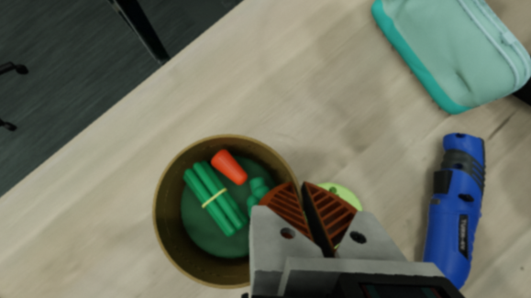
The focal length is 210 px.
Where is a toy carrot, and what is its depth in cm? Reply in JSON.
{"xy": [237, 175], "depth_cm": 20.5}
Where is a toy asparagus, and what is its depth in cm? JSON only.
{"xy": [237, 219], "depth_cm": 19.7}
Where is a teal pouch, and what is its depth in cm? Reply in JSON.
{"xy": [455, 49], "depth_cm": 26.2}
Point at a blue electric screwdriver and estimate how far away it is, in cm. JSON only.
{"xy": [464, 163], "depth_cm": 26.5}
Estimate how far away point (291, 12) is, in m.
0.340
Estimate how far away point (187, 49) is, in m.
0.341
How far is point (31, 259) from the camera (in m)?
0.312
